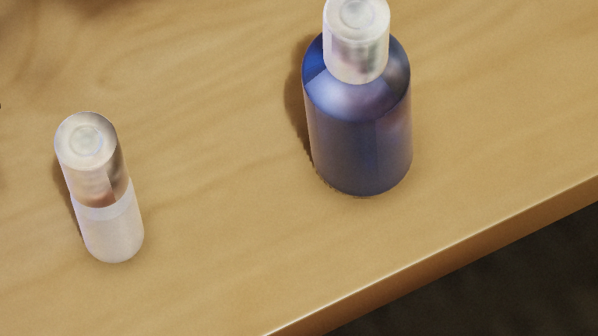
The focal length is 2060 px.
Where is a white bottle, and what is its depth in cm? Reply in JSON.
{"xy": [104, 233], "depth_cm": 67.6}
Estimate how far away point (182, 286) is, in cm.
70.2
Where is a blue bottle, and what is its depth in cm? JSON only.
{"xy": [365, 117], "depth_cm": 64.8}
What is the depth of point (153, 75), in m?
0.732
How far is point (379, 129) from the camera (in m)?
0.658
